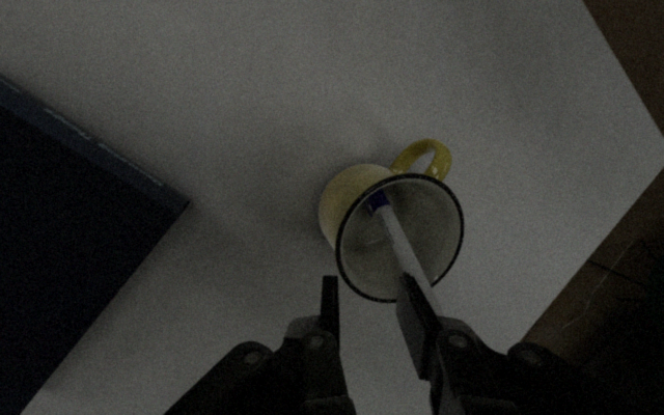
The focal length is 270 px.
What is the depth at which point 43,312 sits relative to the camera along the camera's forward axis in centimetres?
18.4

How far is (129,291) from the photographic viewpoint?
237mm

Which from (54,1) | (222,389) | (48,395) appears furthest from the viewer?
(48,395)

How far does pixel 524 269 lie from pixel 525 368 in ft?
1.105

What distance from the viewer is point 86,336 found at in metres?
0.239

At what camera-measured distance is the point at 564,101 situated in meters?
0.291

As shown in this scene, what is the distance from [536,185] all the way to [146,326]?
43.3cm

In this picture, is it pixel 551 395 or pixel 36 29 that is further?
pixel 36 29

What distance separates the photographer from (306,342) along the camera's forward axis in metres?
0.082

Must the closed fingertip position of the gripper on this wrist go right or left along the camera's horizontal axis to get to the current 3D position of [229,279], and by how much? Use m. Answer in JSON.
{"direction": "left", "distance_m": 0.113}

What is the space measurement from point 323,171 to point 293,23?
119 mm

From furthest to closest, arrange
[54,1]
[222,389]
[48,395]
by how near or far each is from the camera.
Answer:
1. [48,395]
2. [54,1]
3. [222,389]

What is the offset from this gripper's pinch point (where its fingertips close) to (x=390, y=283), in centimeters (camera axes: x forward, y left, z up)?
(8.2, -2.9, -1.8)

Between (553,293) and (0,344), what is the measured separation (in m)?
0.562

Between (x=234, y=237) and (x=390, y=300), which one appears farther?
(x=234, y=237)

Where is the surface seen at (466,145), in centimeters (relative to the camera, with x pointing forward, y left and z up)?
(27.7, -13.7, 6.3)

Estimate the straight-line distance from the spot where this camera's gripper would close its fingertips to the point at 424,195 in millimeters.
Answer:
115

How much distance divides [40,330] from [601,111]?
553 mm

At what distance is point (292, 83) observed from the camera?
0.730 ft

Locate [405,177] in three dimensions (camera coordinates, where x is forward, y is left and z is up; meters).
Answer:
(0.174, -0.047, 0.019)

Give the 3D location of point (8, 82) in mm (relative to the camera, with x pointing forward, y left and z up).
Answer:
(167, 198, 77)

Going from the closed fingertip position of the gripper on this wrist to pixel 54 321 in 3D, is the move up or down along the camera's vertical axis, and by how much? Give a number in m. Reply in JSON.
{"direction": "down", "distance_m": 0.037}

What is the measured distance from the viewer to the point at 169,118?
209 mm

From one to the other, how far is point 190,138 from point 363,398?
1.167ft

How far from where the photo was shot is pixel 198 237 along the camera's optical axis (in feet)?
0.783

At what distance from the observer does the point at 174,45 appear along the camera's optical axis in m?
0.197

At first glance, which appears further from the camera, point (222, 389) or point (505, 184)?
point (505, 184)
